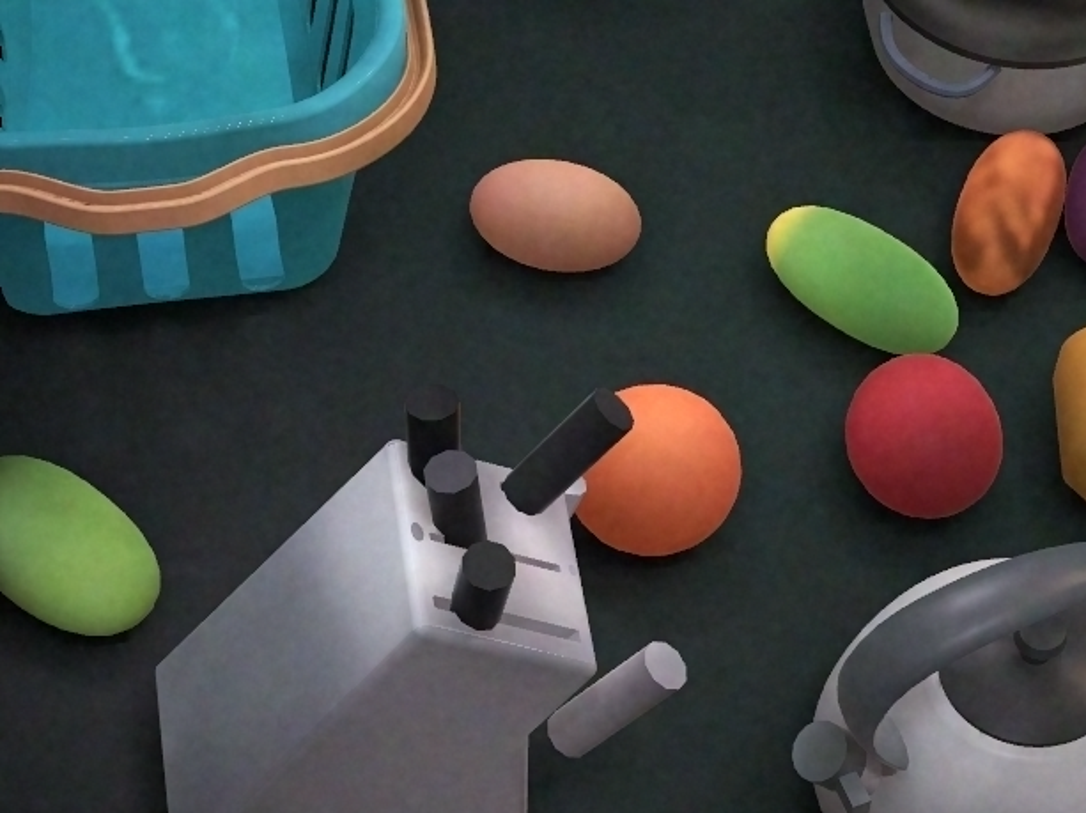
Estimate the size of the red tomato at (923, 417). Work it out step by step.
Physical size ≈ 5.5 cm
Edge pixels: (923, 354), (923, 516)
Size in pixels = 516 - 354 = 162 px
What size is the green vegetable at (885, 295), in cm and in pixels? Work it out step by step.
Physical size ≈ 7.6 cm
Edge pixels: (774, 222), (951, 339)
Size in pixels = √((951 - 774)² + (339 - 222)²) = 212 px
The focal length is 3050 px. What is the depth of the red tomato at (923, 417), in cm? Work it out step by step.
Distance = focal length × physical size / size in pixels = 3050 × 5.5 / 162 = 103.5 cm
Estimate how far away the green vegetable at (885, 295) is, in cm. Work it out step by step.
Distance = focal length × physical size / size in pixels = 3050 × 7.6 / 212 = 109.3 cm
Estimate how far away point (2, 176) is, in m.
0.95
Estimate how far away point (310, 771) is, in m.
0.89
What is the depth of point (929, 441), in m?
1.00
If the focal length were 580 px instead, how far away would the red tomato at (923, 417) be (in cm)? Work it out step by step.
Distance = focal length × physical size / size in pixels = 580 × 5.5 / 162 = 19.7 cm
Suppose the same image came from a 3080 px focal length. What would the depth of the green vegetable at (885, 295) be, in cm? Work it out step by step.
Distance = focal length × physical size / size in pixels = 3080 × 7.6 / 212 = 110.4 cm
